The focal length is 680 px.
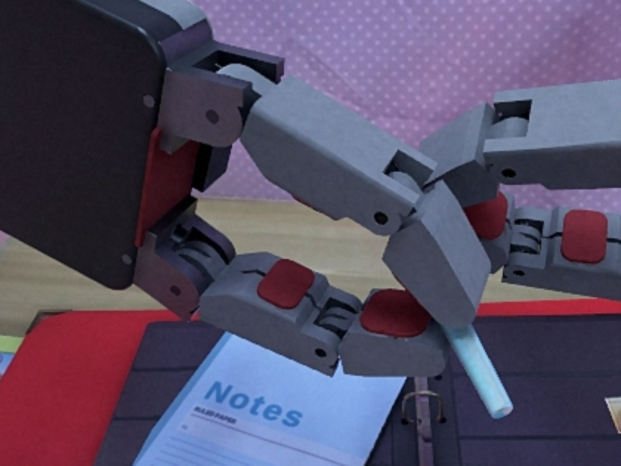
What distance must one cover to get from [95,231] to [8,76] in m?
0.08

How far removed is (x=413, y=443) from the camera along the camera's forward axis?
17.31 inches

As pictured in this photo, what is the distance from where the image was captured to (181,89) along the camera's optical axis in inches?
10.57

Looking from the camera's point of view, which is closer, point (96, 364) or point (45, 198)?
point (45, 198)

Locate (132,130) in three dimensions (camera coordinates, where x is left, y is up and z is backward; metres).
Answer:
(0.074, 0.042, -0.287)

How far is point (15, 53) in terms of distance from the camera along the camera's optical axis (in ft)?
0.95

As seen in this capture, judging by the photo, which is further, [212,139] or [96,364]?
[96,364]

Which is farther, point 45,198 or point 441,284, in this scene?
point 45,198

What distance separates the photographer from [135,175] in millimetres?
300

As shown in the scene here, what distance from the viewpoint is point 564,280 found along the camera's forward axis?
337 millimetres

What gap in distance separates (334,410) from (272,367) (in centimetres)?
6.3

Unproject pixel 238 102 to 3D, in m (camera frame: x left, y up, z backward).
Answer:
(0.027, 0.050, -0.261)

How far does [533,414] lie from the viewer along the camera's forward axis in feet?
1.47

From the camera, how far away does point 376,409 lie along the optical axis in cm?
45.6

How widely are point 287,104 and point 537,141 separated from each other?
101 mm

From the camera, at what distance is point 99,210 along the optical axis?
0.32m

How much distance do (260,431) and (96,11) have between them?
0.958 feet
